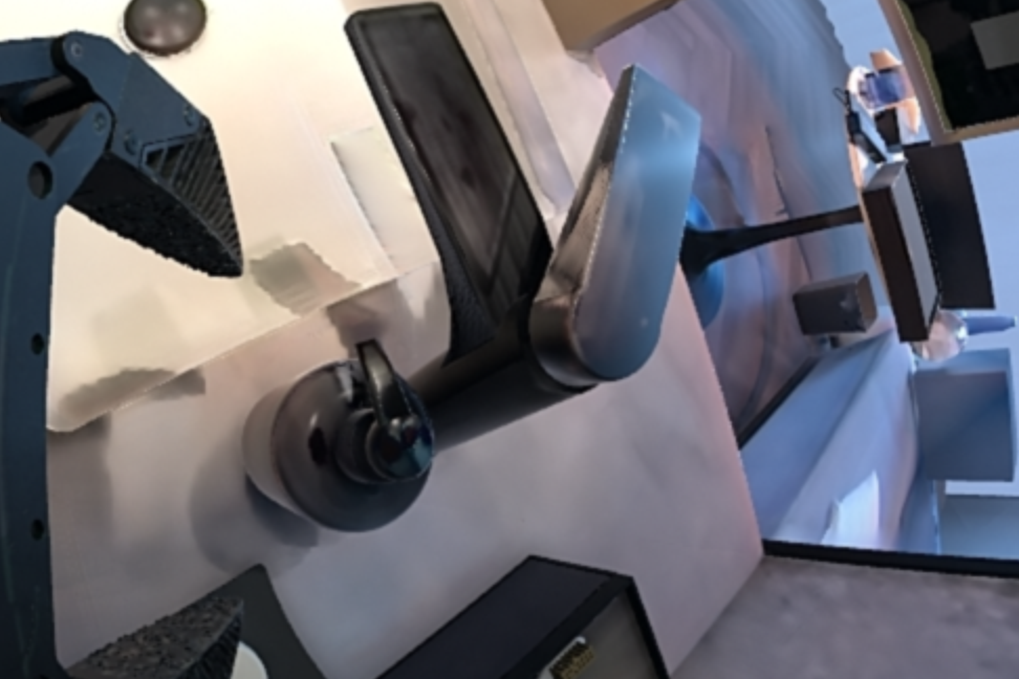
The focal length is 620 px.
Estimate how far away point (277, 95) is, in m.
0.401
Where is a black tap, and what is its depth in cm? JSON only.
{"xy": [424, 47], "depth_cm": 19.0}
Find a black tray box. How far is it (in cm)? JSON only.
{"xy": [451, 671], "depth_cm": 29.6}
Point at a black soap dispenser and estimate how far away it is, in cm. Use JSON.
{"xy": [305, 445], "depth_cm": 21.0}
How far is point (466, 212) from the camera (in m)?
0.204
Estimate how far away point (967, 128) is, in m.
0.249
